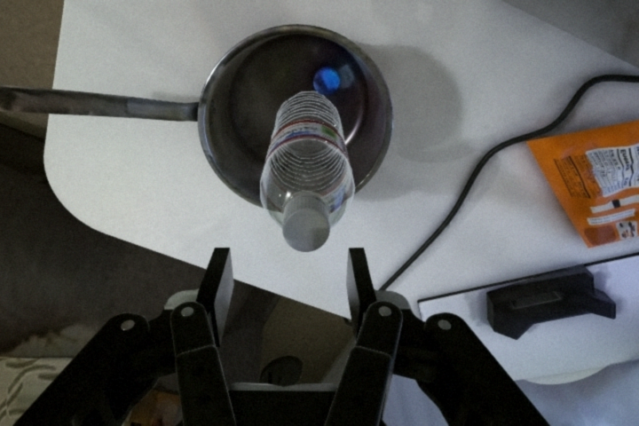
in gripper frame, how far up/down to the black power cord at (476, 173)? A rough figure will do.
down 5 cm
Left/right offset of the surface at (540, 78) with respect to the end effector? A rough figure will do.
right 23 cm
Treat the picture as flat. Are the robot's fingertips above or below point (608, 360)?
above
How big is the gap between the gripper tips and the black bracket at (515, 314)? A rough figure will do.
42 cm
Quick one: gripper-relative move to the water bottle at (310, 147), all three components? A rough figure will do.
right 1 cm / up 3 cm / forward 8 cm
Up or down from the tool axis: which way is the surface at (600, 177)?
down
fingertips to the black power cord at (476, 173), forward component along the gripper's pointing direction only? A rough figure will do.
23 cm
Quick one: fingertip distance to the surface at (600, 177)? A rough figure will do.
38 cm
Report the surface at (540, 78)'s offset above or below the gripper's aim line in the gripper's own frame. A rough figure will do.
up 4 cm
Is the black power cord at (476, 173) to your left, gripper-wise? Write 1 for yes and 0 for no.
0
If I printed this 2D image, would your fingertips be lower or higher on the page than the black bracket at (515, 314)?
higher
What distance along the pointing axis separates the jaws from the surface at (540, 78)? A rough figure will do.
23 cm
